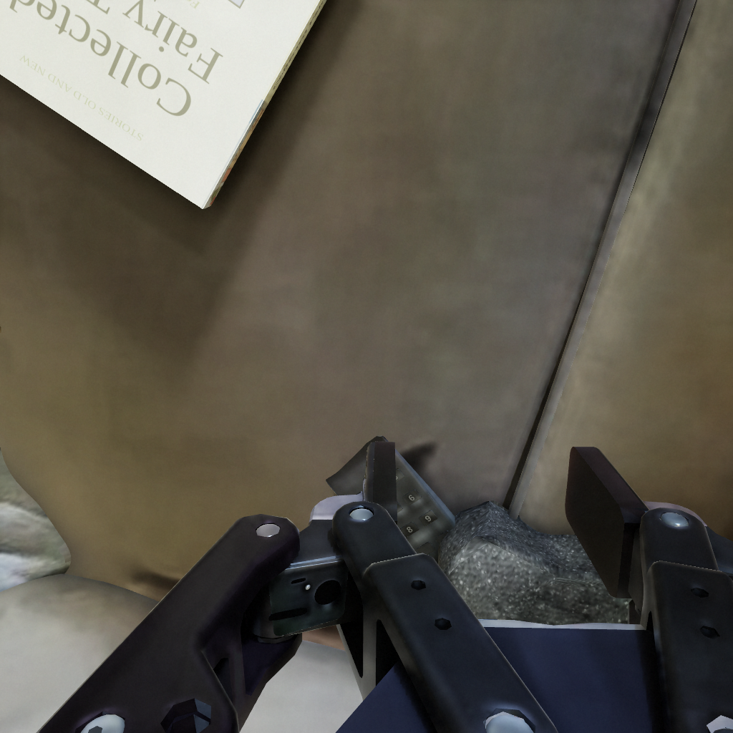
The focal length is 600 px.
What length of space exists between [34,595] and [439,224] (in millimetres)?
320

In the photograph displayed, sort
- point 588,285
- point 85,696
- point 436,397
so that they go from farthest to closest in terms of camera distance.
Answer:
point 436,397 → point 588,285 → point 85,696

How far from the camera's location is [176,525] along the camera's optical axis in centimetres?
35.3

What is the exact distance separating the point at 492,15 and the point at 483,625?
0.782ft

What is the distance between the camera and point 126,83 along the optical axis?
23.6cm

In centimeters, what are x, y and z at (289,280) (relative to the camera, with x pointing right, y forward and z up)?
(-3.7, 28.8, 4.1)

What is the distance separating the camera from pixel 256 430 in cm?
32.0

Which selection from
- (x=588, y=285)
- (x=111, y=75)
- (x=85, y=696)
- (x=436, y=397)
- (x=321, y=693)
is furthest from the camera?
(x=321, y=693)

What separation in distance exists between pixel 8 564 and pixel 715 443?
397mm

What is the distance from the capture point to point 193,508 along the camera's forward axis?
34.6cm

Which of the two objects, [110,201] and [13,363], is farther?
[13,363]

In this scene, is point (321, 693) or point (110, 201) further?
point (321, 693)

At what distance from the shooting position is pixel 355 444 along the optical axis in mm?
318

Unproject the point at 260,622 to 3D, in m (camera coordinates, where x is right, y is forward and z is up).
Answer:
(-0.021, 0.116, -0.050)

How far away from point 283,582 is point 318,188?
0.199 meters

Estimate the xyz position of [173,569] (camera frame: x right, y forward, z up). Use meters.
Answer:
(-0.119, 0.369, -0.125)

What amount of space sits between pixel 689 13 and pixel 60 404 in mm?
350

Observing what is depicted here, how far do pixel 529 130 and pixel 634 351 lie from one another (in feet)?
0.373

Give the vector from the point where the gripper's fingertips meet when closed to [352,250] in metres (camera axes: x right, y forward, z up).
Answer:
(-0.038, 0.109, 0.084)

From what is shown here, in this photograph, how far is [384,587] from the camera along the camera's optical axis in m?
0.093

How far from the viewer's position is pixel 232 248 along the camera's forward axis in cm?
28.5

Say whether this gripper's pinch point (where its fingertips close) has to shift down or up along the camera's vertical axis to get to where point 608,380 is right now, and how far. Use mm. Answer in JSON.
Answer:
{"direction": "up", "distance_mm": 23}

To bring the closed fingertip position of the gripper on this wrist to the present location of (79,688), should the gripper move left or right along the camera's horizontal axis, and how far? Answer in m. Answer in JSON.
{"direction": "left", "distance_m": 0.070}

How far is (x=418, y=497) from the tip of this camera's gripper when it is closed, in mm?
157

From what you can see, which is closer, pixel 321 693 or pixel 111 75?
pixel 111 75

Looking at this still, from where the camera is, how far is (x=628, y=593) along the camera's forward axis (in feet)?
0.430

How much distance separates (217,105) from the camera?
23.8 centimetres
